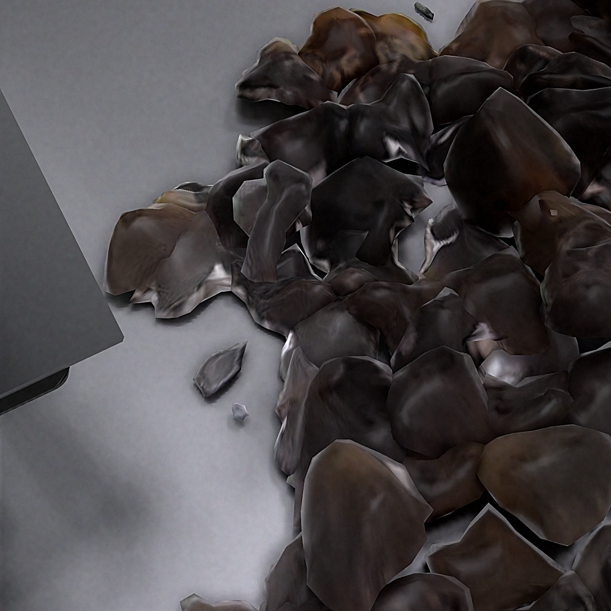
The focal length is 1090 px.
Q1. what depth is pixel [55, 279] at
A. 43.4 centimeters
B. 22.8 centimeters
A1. B

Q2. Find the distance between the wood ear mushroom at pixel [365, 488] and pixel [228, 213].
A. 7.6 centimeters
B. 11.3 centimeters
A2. B

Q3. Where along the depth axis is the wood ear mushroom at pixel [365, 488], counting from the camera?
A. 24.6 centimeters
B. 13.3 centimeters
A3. A

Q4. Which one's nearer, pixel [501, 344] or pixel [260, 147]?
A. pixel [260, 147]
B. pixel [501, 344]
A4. B

